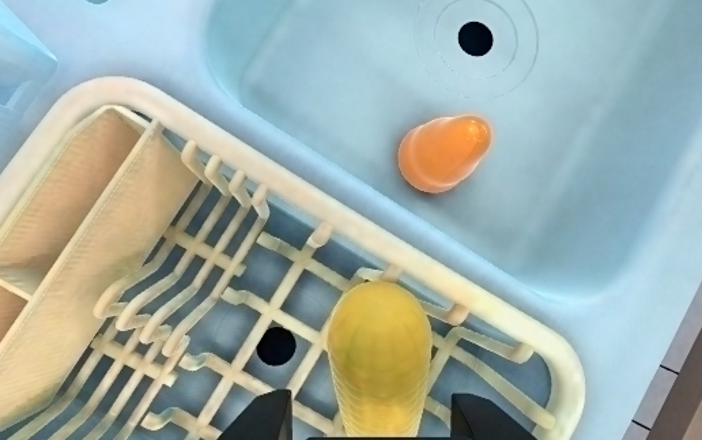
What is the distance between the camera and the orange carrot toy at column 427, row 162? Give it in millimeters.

159 millimeters

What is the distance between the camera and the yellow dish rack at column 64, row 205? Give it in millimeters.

124 millimeters

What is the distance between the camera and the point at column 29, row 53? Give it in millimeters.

111 millimeters

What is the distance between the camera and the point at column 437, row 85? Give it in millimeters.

192 millimeters

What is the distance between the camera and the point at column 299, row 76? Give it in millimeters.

185 millimeters

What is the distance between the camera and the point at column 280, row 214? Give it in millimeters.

177 millimeters

